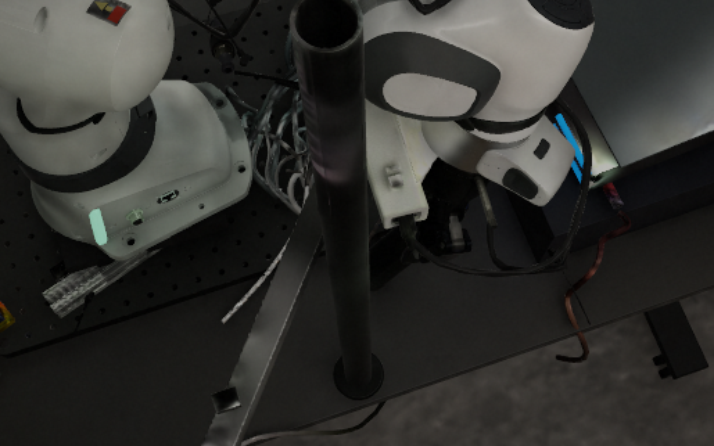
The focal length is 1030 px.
1. Which has the lower depth value, the surface at column 244, row 151 or the surface at column 368, row 413?
The surface at column 244, row 151.
2. the surface at column 63, row 112 further from lens than the surface at column 143, row 190
Return a boolean.
False
3. Distance, the surface at column 244, row 151 to the surface at column 291, row 395?
25.4 cm.
